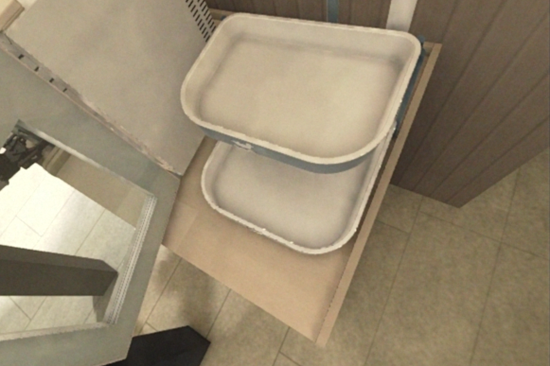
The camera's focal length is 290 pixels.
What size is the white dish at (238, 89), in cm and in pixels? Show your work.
Actual size ≈ 34.3 cm
Edges: (185, 76), (400, 102)
Size in the image = √((400 − 185)² + (102 − 76)²) = 217 px
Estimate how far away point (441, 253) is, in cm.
125.6
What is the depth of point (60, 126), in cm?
40.1
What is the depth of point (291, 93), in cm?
48.9
